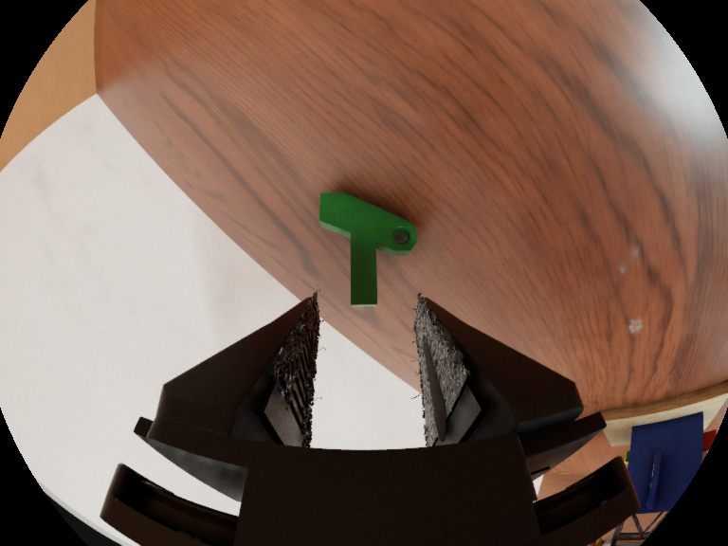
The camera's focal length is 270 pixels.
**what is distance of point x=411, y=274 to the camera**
0.19 m

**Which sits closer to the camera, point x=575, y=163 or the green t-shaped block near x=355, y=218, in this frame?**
point x=575, y=163

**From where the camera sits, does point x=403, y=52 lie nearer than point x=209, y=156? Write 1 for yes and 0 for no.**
1

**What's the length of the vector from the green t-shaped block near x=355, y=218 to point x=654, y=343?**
0.25 m

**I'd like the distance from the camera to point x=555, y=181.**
0.09 m

